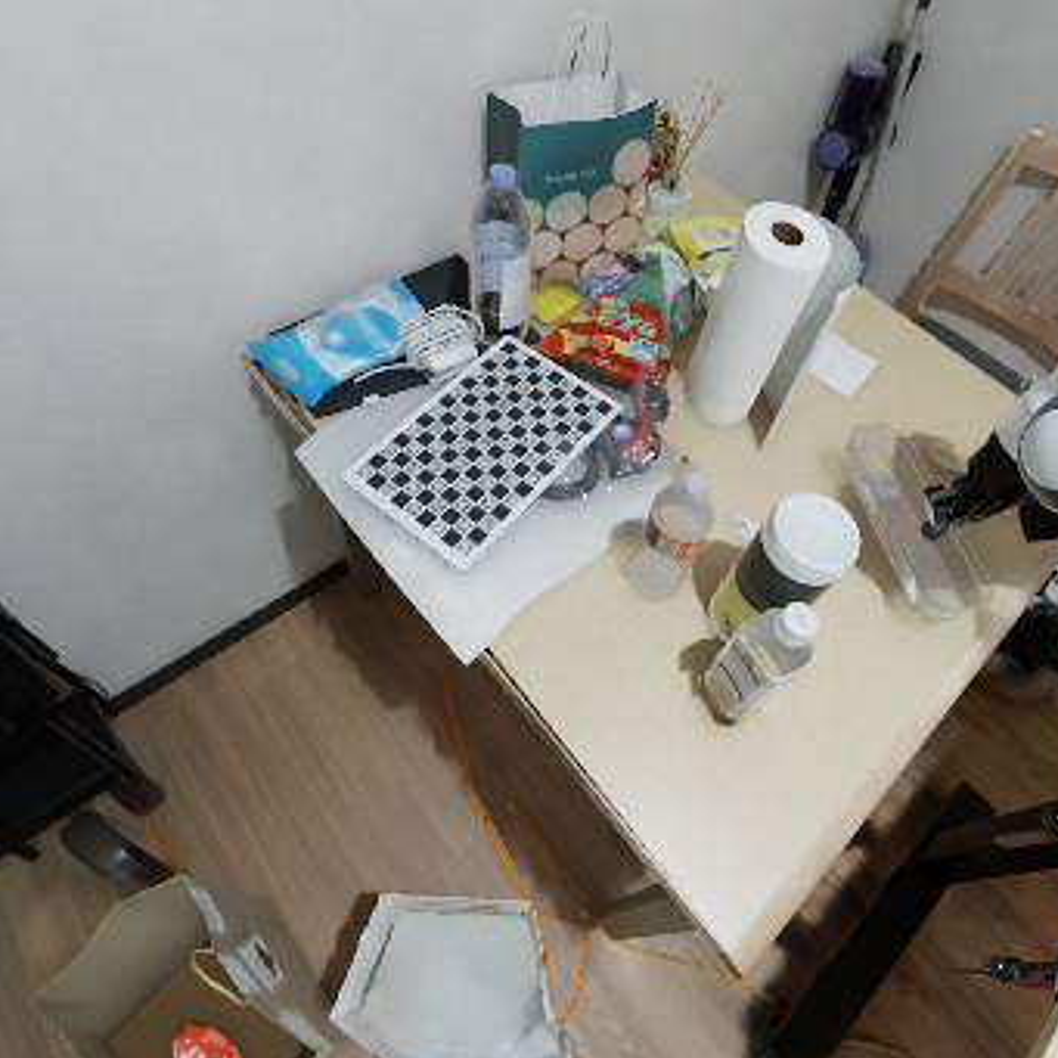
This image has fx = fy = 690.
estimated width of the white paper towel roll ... 6.1 inches
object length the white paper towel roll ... 11.6 inches
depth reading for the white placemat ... 30.3 inches
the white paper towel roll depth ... 32.7 inches
